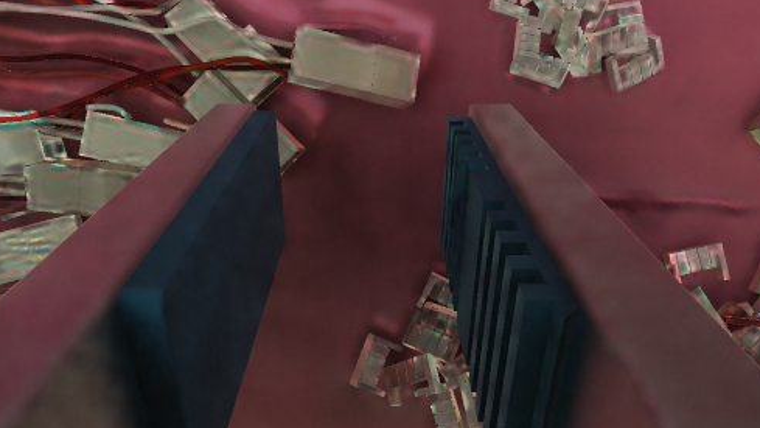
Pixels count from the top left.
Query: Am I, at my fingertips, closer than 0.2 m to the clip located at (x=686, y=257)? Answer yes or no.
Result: yes
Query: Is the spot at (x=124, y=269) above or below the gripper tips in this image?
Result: below
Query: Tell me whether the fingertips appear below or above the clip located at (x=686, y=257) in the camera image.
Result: above
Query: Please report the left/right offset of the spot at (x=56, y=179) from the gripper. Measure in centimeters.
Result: 6.7 cm to the left
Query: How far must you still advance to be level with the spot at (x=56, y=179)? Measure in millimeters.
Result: approximately 30 mm
